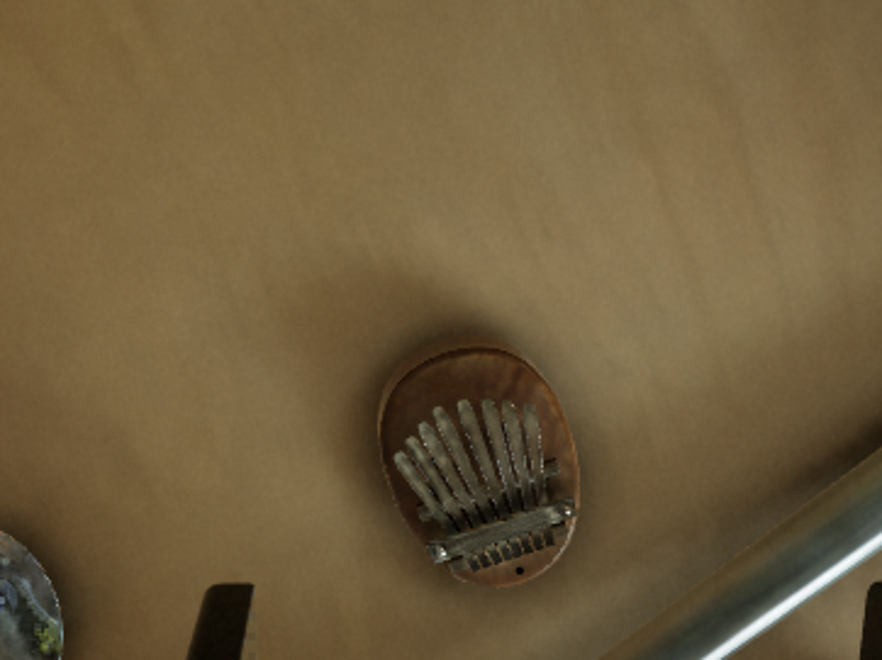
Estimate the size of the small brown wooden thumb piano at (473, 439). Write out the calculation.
True size ≈ 7.1 cm
Edges: (440, 341), (521, 583)
Size in pixels = √((521 - 440)² + (583 - 341)²) = 255 px
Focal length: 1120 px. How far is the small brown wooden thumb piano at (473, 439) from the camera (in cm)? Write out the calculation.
Depth = focal length · true size / size in pixels = 1120 · 7.1 / 255 = 31.2 cm
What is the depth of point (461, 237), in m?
0.303
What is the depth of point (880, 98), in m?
0.298
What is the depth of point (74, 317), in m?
0.304
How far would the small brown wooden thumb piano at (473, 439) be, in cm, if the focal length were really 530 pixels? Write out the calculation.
Depth = focal length · true size / size in pixels = 530 · 7.1 / 255 = 14.8 cm
